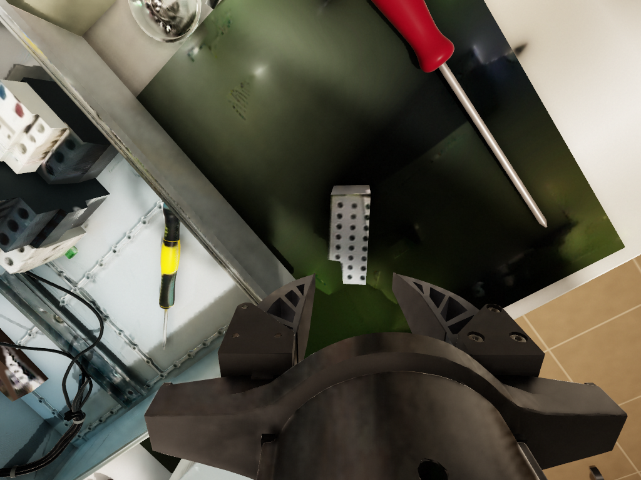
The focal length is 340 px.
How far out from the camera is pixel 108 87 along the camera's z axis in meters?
0.235

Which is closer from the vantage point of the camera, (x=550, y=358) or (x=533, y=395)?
(x=533, y=395)

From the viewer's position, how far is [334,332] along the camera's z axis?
0.328 m

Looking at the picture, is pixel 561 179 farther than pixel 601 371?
No

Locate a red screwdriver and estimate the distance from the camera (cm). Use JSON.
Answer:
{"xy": [402, 13], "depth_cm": 21.2}

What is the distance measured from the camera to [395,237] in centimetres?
28.8

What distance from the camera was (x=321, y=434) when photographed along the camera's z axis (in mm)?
76

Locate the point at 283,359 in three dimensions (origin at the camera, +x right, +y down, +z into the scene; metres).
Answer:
(-0.012, 0.040, 0.114)

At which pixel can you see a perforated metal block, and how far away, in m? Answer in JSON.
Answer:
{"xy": [357, 220], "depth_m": 0.251}

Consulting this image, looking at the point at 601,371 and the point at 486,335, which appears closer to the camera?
the point at 486,335

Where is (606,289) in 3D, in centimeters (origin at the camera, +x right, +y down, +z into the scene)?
(96.0, 16.5, 114.0)

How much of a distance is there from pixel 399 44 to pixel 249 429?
0.819ft

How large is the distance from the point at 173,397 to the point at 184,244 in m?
0.200

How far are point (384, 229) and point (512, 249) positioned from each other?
10.7 centimetres

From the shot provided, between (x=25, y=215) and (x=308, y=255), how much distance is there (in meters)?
0.202

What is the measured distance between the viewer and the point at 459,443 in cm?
6.8

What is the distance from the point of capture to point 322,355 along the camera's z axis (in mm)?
96

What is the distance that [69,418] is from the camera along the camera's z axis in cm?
32.1

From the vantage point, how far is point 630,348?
1.207 m
